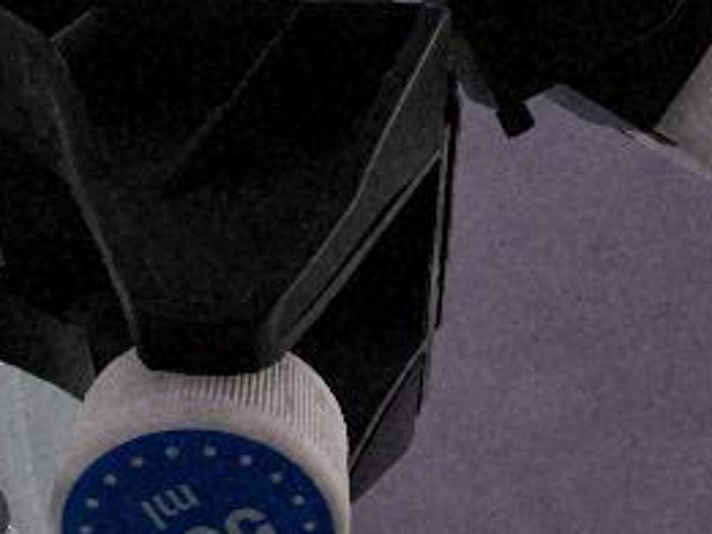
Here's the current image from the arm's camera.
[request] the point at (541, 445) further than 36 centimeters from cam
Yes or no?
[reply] yes
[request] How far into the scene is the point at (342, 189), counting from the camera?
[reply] about 9.6 centimeters
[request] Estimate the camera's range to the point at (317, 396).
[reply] about 8.2 centimeters
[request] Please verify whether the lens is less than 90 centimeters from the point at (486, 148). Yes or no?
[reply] yes
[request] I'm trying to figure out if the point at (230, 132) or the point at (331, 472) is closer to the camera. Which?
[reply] the point at (331, 472)
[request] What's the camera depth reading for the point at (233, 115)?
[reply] about 11.3 centimeters
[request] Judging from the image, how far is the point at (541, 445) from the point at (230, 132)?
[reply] about 54.9 centimeters
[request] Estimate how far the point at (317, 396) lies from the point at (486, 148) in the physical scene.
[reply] about 54.9 centimeters
